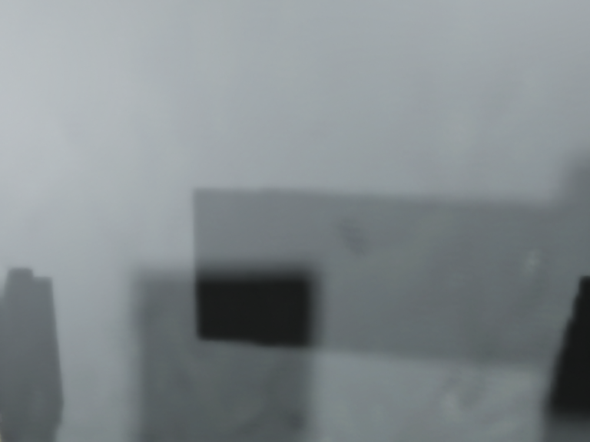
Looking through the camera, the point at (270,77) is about 9.9 centimeters away.
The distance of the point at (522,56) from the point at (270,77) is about 3.5 centimeters.
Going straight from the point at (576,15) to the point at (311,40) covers 3.5 centimeters.
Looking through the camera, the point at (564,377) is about 10.2 centimeters away.
